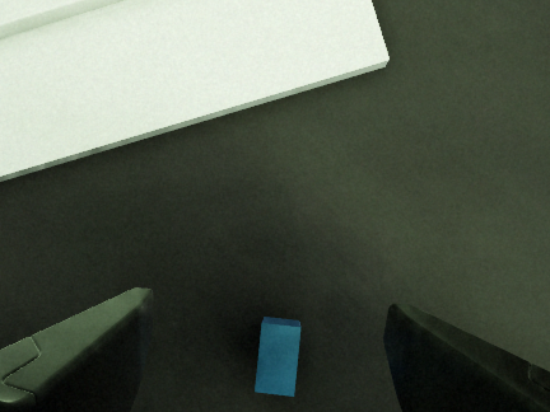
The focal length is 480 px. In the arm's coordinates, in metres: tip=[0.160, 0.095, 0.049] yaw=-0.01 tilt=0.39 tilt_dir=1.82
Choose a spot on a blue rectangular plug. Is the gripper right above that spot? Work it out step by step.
Blue rectangular plug: pixel (278, 343)
Going straight down, the gripper lands at: (275, 296)
Gap right in the picture ≈ 0.002 m
Gap up in the picture ≈ -0.012 m
Picture right, in the arm's axes = (cos(yaw), sin(yaw)) = (cos(-0.01), sin(-0.01)) = (1.000, -0.010)
Picture up, in the arm's axes = (-sin(yaw), cos(yaw)) = (0.010, 1.000)
Move = gap right × picture right + gap up × picture up = 0.002 × (1.000, -0.010) + (-0.012) × (0.010, 1.000) = (0.002, -0.012) m
Goal = tip + move = (0.160, 0.095) + (0.002, -0.012) = (0.162, 0.083) m
Length of the move = √(0.002² + (-0.012)²) = 0.012 m
Lined up (within 0.02 m)? 0.012 < 0.02, so yes
